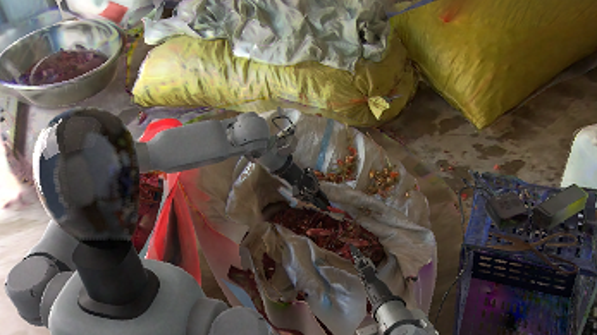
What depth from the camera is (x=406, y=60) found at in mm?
2826

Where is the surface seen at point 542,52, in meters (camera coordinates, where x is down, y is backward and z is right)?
(-0.458, -2.623, 0.968)

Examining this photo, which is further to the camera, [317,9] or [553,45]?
[317,9]

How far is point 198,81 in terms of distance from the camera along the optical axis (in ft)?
9.213

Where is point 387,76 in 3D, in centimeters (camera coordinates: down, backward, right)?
(-37.1, -265.0, 36.3)

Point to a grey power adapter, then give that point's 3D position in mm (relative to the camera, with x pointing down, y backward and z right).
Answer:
(547, 212), at (107, -1590, 597)

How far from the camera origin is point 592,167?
1929 millimetres

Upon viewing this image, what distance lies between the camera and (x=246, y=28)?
2.788 m

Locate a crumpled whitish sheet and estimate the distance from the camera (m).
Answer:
[338, 12], 2.849 m

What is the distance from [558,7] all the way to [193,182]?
184.3 centimetres

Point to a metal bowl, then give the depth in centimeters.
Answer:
(88, 83), 300.0 centimeters

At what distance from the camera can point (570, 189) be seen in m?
1.639

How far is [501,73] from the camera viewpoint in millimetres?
2585

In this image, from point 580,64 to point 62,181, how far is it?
7.880 ft

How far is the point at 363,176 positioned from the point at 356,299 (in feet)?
1.353

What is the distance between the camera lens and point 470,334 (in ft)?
6.256

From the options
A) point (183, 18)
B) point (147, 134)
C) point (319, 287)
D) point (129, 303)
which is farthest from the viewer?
point (183, 18)

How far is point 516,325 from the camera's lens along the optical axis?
1.916 m

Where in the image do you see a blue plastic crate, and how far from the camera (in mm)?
[473, 296], 2007 mm

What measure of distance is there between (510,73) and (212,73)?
4.001ft

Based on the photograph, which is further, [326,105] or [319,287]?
[326,105]

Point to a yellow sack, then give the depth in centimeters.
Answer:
(171, 83), 291.5 centimeters
